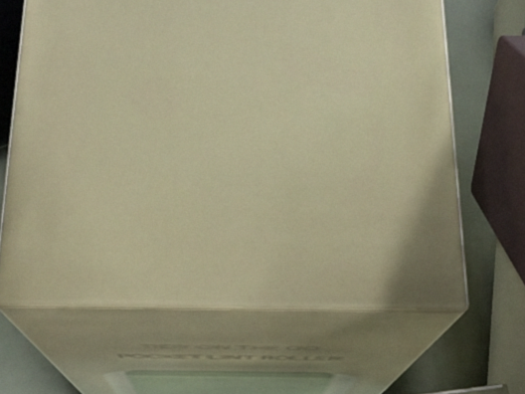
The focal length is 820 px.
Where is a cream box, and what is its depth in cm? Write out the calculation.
Location: (149, 189)
Endpoints: (7, 162), (457, 166)
Size in the image = √((457 - 7)² + (166 - 162)²) = 450 px
True size ≈ 4.8 cm
Depth = focal length × true size / size in the image = 820 × 4.8 / 450 = 8.7 cm
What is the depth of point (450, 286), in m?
0.08
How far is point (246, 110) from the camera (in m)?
0.09
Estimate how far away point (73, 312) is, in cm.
8.6
